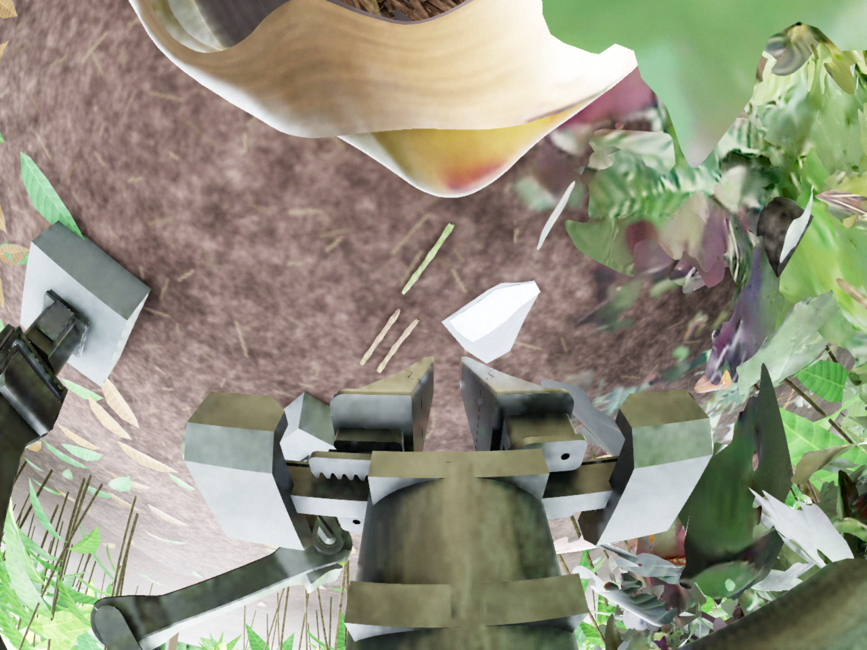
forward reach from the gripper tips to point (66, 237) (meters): 0.094
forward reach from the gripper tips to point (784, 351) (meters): 0.050
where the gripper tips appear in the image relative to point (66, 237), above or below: below
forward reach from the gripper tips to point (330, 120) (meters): 0.022
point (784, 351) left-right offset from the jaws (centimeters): right: 33.3
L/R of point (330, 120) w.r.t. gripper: left
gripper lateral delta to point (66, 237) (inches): left: 15.1
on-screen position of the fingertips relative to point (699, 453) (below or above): above
